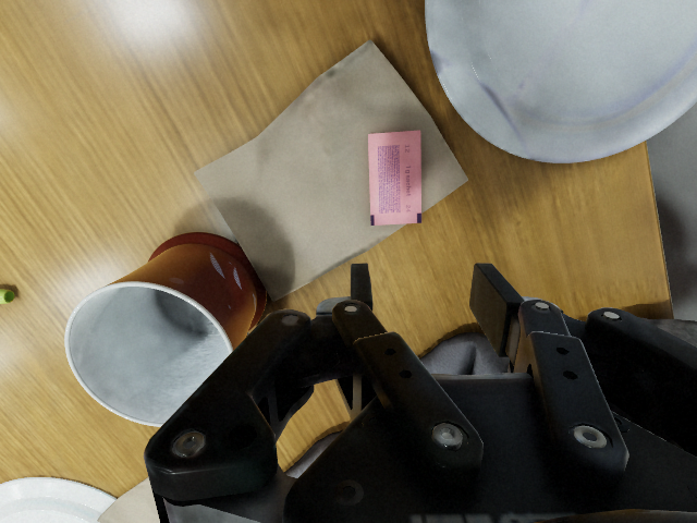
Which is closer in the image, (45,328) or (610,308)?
(610,308)

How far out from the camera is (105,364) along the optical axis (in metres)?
0.234

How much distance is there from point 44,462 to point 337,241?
353 millimetres

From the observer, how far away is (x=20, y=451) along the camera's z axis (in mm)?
366

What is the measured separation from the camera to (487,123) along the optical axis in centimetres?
25.0

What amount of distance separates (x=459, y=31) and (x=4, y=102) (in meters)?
0.288

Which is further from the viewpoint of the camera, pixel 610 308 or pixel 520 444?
pixel 610 308

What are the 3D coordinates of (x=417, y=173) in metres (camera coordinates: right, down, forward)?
(0.045, -0.058, 0.260)

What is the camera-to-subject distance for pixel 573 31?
0.222 metres

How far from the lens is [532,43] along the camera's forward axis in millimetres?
225

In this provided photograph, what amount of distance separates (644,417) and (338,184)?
0.673 feet

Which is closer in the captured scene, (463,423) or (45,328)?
(463,423)

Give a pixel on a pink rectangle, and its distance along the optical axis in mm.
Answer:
(396, 190), 263 mm

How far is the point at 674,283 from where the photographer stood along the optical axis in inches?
20.29

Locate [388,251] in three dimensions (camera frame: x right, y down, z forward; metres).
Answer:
(0.029, -0.007, 0.286)

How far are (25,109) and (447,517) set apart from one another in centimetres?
32.7

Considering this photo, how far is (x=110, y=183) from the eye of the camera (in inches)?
10.73

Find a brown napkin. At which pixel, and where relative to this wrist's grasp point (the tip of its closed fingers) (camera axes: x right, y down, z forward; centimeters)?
[319,194], offset (-5.0, -5.4, 9.9)

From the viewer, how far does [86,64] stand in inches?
9.68
